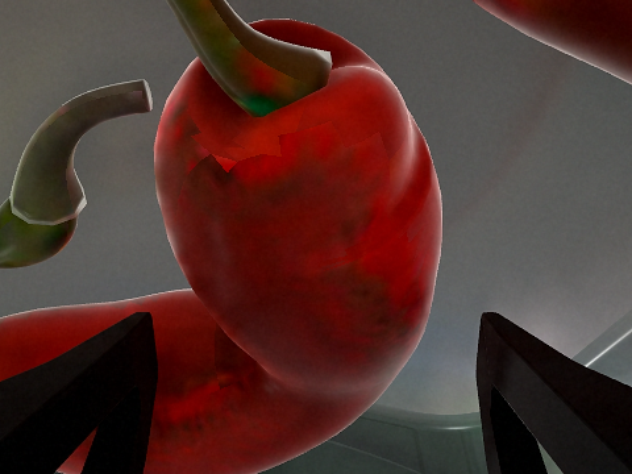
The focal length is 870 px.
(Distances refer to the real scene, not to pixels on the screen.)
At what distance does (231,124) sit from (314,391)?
2.09 inches

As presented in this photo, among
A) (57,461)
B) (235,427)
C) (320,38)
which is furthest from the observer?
(235,427)

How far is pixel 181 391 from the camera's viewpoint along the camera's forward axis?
163mm

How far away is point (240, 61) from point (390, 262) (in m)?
0.035

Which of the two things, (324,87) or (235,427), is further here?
(235,427)

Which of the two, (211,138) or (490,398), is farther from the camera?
(490,398)

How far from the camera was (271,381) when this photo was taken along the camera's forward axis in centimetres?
15.5

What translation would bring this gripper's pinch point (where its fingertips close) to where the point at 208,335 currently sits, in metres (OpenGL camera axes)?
(-0.021, 0.001, -0.007)

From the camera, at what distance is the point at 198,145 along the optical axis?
0.379ft

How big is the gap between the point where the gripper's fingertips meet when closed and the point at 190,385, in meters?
0.025

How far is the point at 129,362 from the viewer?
14.0cm

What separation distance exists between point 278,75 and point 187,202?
21 millimetres

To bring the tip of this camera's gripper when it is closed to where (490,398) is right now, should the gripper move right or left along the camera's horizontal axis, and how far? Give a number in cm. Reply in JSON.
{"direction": "right", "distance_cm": 2.9}

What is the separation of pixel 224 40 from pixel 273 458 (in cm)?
8.9

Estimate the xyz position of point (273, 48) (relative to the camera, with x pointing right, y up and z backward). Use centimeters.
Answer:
(-0.6, 2.5, -11.3)

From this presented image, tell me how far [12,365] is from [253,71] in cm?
9.1

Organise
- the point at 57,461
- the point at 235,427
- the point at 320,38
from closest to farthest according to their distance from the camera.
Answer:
1. the point at 57,461
2. the point at 320,38
3. the point at 235,427

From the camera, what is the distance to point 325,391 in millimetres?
149

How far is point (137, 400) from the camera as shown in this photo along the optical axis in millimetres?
148

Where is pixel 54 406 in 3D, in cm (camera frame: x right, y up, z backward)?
(-3.2, -2.1, -10.8)

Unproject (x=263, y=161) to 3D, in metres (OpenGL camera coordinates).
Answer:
(-0.007, 0.010, -0.112)

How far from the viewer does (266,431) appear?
0.530 feet

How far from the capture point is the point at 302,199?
0.113 metres

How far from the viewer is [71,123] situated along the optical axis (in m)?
0.148

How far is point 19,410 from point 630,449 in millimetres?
69

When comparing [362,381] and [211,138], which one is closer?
[211,138]

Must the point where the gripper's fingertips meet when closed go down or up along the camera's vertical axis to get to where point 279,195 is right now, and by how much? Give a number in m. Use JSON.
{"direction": "up", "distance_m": 0.025}
